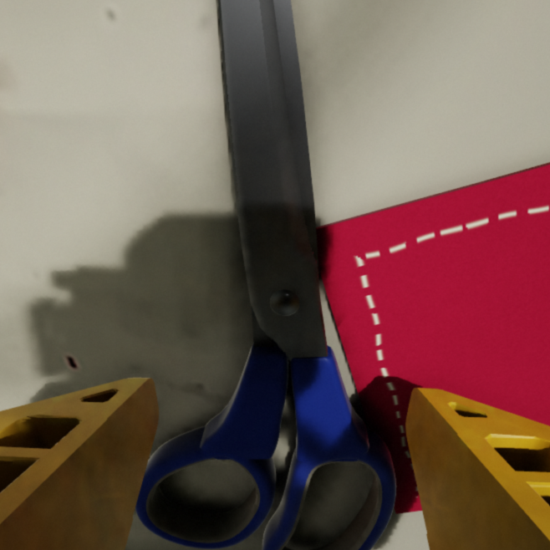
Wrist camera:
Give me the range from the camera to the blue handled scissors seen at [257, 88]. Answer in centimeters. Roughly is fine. ~7 centimeters
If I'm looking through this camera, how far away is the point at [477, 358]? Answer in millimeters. ~103 millimeters
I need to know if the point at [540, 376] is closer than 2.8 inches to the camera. nope
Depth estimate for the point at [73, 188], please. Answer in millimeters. ~88 millimeters
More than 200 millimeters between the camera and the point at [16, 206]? nope
